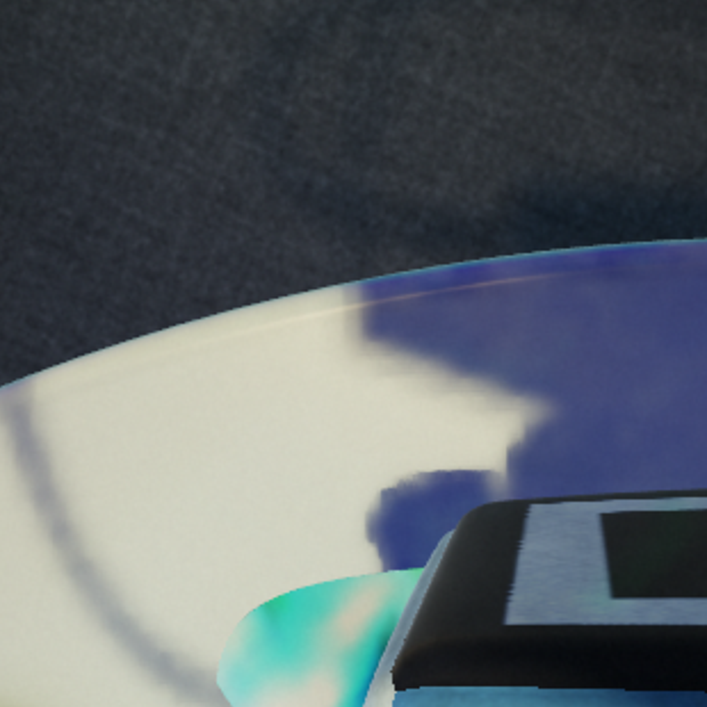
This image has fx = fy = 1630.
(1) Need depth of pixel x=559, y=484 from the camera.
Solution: Looks like 13.3 in.
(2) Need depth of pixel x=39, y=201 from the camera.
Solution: Looks like 56.0 in.
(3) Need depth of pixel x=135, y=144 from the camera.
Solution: Looks like 55.5 in.
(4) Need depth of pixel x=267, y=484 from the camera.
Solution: Looks like 13.5 in.
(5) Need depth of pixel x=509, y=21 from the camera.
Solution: Looks like 54.0 in.
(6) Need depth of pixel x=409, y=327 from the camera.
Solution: Looks like 13.2 in.
